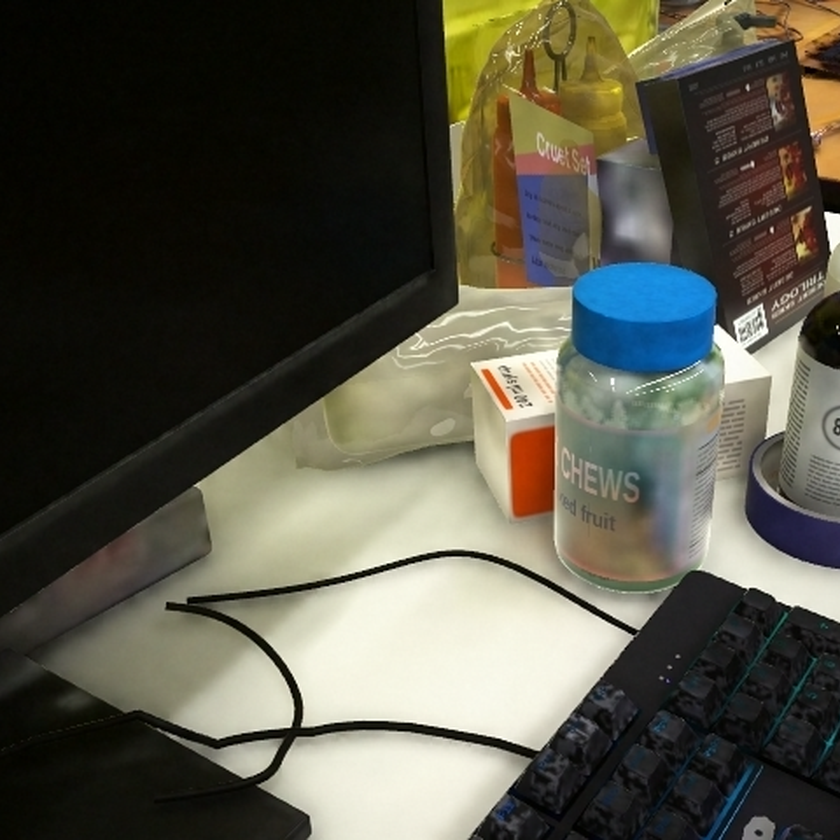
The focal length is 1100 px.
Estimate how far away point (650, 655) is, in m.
0.43
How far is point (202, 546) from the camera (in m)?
0.51
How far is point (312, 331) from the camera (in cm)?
38.4
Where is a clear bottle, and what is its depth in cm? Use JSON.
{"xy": [618, 482], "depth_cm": 46.1}
